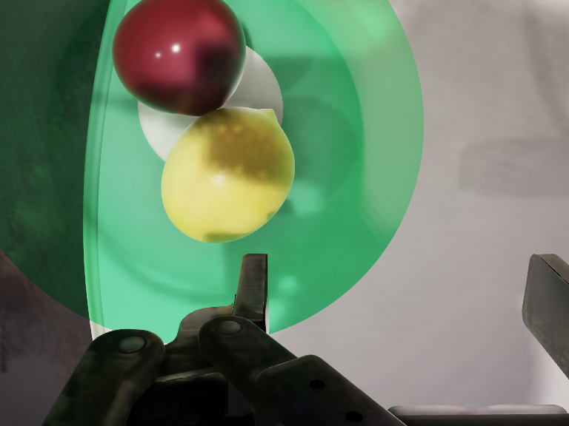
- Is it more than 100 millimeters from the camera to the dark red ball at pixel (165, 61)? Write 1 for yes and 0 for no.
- 1
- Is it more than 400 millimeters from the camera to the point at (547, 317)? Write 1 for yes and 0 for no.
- 0
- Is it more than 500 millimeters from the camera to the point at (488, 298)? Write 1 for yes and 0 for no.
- 0
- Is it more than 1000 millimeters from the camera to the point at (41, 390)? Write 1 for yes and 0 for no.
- 1
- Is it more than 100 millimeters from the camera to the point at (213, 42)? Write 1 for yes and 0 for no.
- 1
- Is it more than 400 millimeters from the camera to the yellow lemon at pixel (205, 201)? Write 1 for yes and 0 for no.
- 0
